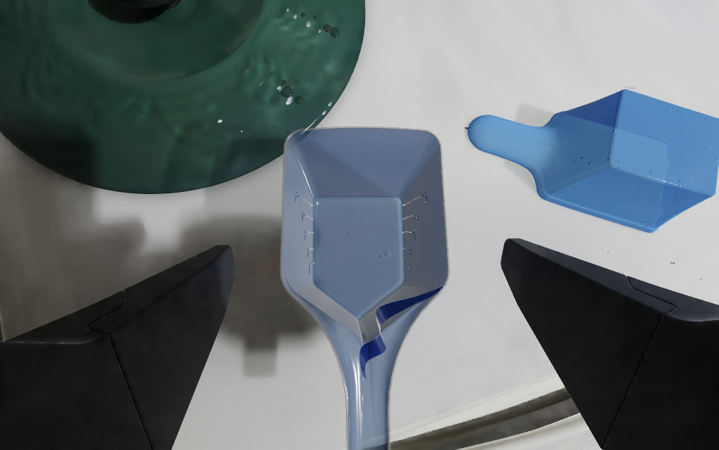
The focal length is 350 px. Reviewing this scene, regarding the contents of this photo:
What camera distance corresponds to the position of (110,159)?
19.6cm

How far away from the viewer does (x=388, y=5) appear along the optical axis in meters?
0.23

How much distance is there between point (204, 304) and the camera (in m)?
0.09

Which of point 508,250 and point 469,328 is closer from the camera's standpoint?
point 508,250

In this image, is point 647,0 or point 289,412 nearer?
point 289,412

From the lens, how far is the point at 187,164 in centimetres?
19.8

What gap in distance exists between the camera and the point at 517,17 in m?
0.24

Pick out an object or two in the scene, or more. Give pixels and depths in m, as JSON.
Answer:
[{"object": "clear blue measuring cup", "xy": [341, 248], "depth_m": 0.201}]

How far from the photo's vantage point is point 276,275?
19.7cm

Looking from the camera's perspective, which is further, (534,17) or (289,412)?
(534,17)

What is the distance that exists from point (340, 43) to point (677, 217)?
0.23 m

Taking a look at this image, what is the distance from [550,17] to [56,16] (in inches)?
12.17

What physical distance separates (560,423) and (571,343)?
0.560ft

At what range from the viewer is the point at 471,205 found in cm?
21.0

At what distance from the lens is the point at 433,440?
0.23m

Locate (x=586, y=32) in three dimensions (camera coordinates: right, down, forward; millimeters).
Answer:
(154, -130, 236)

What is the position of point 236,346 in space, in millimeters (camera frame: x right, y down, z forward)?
(-67, 66, 189)

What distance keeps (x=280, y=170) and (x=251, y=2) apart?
0.11 meters
